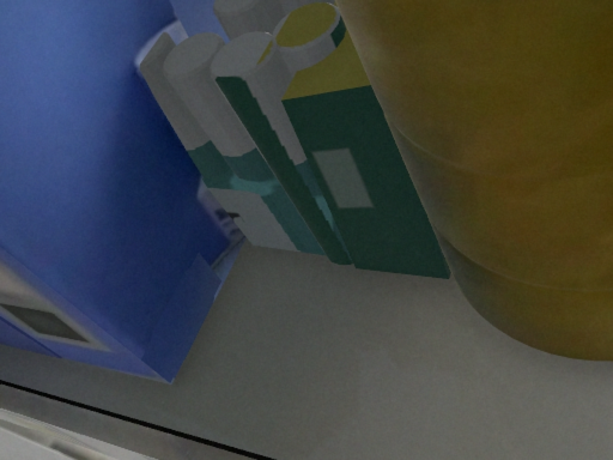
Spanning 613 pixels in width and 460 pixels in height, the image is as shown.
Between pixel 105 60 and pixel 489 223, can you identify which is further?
pixel 105 60

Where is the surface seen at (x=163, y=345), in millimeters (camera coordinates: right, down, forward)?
(-56, 45, 228)

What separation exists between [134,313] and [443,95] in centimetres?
14.4

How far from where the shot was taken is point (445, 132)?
119 mm

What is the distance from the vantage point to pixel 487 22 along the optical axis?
3.56 inches

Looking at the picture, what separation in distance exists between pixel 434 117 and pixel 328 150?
0.06m

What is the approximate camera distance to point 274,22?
197 mm

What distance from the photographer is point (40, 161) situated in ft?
0.53

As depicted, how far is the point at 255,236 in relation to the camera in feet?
0.84

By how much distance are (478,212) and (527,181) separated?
0.064 ft

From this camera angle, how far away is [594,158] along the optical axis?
108mm

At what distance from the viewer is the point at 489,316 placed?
0.19 meters

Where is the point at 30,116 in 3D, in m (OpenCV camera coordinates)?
(-0.074, -0.030, 0.158)

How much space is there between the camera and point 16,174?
15.7 centimetres

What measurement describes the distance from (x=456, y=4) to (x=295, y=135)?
0.10m

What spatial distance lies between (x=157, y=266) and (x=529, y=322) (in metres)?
0.13

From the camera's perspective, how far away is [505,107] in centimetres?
10.4

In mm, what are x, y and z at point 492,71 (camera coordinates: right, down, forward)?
(31, -27, 98)

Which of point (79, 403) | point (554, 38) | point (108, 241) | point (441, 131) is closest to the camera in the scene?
point (554, 38)

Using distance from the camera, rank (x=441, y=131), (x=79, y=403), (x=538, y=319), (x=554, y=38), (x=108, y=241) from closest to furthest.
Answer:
1. (x=554, y=38)
2. (x=441, y=131)
3. (x=538, y=319)
4. (x=108, y=241)
5. (x=79, y=403)

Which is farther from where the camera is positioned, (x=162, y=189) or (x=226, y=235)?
(x=226, y=235)

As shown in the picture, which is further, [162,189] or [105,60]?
[162,189]
